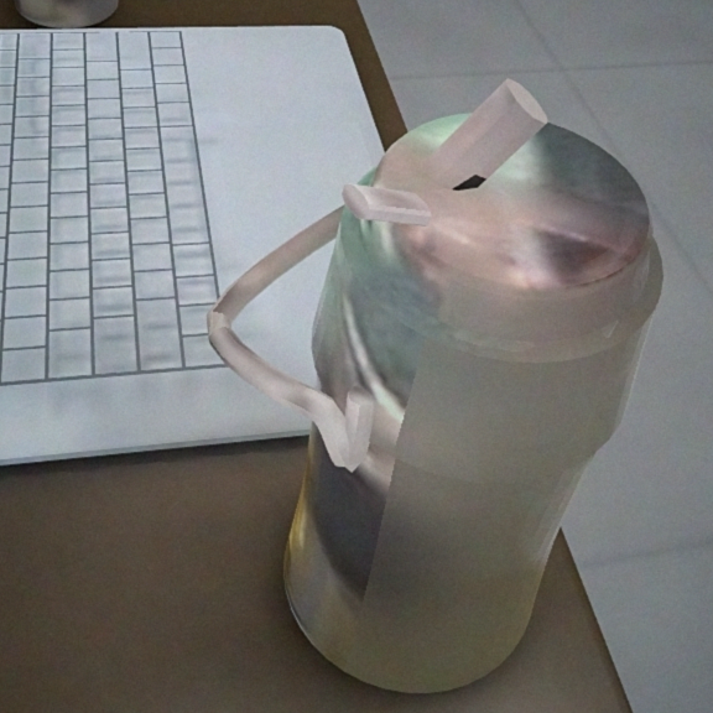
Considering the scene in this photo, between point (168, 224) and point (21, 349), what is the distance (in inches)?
4.12

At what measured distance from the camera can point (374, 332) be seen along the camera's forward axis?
0.809 ft

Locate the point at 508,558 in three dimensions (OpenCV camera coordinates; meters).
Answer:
(0.047, 0.063, 0.305)

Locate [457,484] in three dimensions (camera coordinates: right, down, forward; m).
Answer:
(0.028, 0.035, 0.269)

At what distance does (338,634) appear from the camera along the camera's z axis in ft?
1.155

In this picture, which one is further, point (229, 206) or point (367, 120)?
point (367, 120)

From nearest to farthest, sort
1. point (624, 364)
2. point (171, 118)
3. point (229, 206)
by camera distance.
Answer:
point (624, 364) < point (229, 206) < point (171, 118)

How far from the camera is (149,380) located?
43.0cm

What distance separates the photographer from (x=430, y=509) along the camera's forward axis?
0.918 feet

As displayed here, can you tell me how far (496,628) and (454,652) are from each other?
17mm

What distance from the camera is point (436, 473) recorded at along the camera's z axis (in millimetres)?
263

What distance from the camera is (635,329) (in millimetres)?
244

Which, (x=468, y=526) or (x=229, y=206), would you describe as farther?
(x=229, y=206)

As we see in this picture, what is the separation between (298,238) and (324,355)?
0.161 feet

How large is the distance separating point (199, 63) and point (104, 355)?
0.790 ft

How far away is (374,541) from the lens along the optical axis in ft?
0.996

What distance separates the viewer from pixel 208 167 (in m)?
0.531
